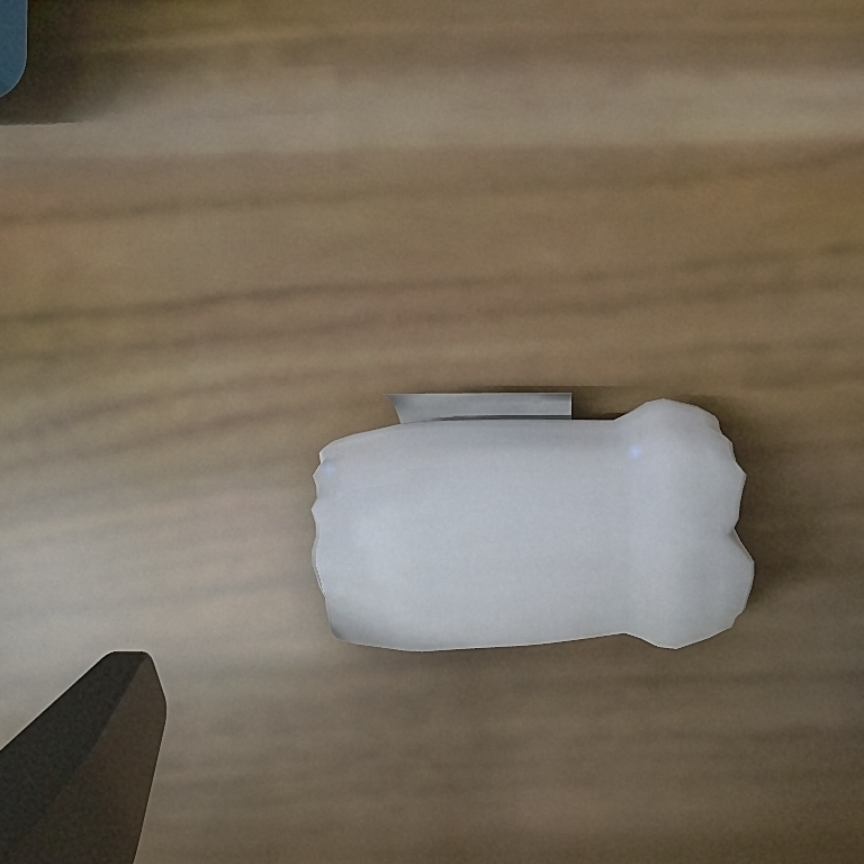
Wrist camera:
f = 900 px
> So is pixel (752, 21) left of the fingers, or right of them?
right
> The gripper tips — how far from the small white cylinder (millimeters)? Just the number.
25
> My fingers vs pixel (845, 185): how far apart, left to right (millimeters)?
53 to the right
